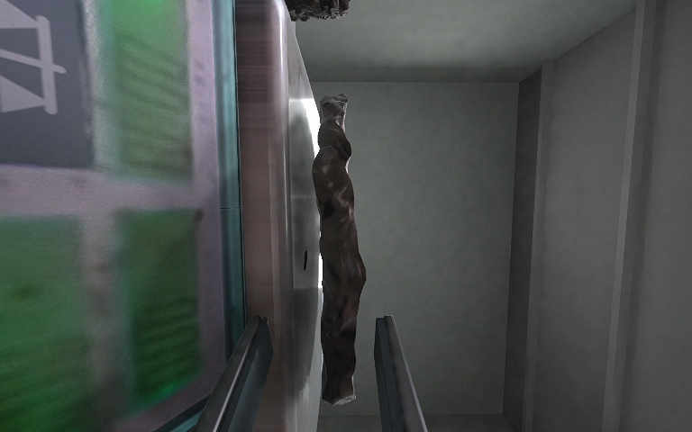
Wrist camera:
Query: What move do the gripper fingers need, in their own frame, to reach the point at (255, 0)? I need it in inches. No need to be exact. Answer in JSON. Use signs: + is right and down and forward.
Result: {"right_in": -1, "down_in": -5, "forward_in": 3}
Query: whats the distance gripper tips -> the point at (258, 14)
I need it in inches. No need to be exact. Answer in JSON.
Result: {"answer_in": 6}
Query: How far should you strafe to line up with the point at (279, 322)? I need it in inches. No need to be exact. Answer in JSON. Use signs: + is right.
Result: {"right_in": -1}
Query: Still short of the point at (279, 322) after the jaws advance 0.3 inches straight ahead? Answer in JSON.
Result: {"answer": true}
